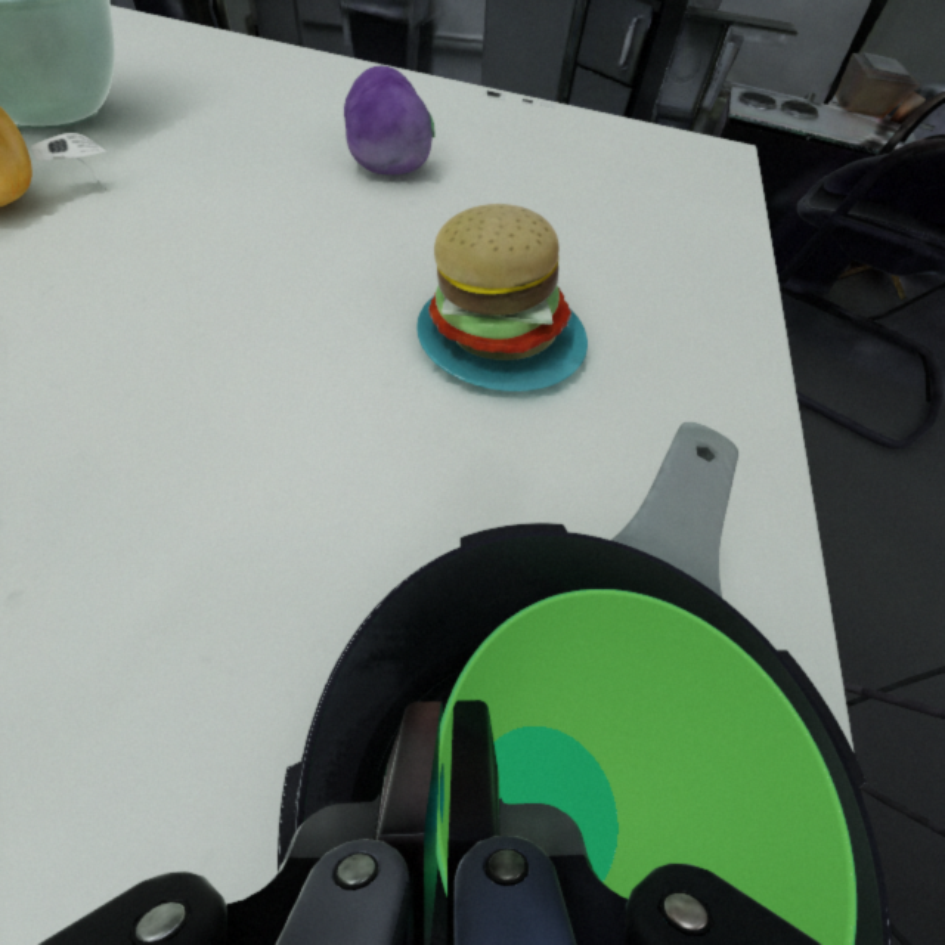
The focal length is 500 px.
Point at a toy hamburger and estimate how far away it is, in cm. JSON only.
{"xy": [507, 242], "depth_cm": 24.7}
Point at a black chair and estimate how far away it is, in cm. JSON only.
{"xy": [871, 228], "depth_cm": 116.6}
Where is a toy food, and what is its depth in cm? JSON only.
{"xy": [521, 303], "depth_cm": 26.0}
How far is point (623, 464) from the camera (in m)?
0.261
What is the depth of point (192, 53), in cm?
55.4
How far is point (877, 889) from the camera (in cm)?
9.5
